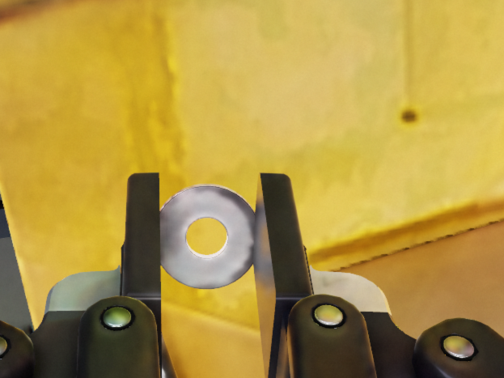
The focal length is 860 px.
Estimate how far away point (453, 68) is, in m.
0.283
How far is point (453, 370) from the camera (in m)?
0.121
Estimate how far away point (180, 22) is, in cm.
26.7
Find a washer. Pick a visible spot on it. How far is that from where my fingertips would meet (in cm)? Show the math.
Where the fingertips would meet: at (206, 209), depth ≈ 17.6 cm
Washer: at (229, 214), depth ≈ 17.7 cm
Forward = object depth − fingertip depth = 17.7 − 17.6 = 0.1 cm
Right of the fingertips ≈ 0.5 cm
Down from the fingertips ≈ 0.1 cm
Straight-line distance = √(forward² + right² + down²) = √(0.1² + 0.5² + 0.1²) = 0.5 cm
